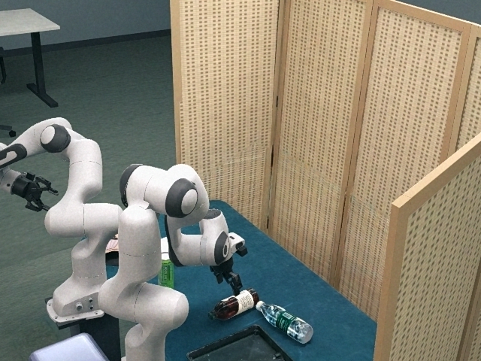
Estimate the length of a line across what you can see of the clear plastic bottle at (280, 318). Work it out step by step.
Physical span ≈ 21.2 cm
Edges: (260, 306), (311, 337)
Apparent span = √((311 - 260)² + (337 - 306)²) = 60 px
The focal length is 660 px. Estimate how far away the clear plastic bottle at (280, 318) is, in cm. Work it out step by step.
Depth = focal length · physical span / apparent span = 660 · 21.2 / 60 = 233.2 cm
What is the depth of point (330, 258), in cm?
301.3
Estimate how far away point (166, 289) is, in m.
1.783
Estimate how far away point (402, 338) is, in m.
1.234
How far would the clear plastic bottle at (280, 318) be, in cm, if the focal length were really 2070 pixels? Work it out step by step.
Depth = focal length · physical span / apparent span = 2070 · 21.2 / 60 = 731.4 cm
